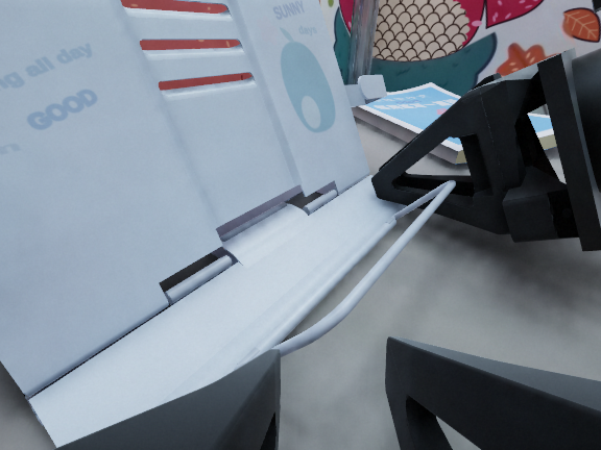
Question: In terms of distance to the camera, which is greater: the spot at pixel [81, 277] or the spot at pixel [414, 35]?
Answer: The spot at pixel [414, 35] is the farther one.

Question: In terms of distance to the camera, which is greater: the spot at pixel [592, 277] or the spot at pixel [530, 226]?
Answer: The spot at pixel [592, 277] is the farther one.

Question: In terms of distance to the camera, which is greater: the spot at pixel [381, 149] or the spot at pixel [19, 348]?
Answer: The spot at pixel [381, 149] is the farther one.

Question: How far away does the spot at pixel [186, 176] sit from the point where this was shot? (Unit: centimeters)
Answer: The spot at pixel [186, 176] sits about 12.5cm away.

